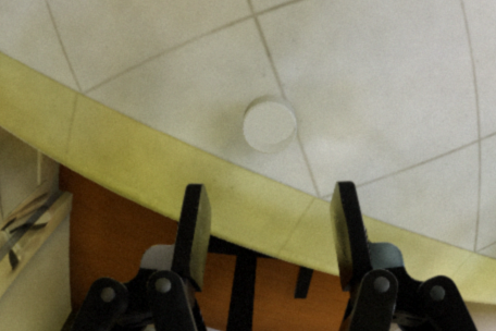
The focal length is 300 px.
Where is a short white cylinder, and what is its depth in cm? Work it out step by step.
Pixel: (258, 129)
Edges: (269, 94), (269, 153)
Span in the image = 153 - 94 = 59 px
Actual span ~ 2.9 cm
Distance = focal length * actual span / span in the image = 300 * 2.9 / 59 = 14.7 cm
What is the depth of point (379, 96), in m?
0.151
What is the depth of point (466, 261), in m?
0.202
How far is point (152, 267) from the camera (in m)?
0.088
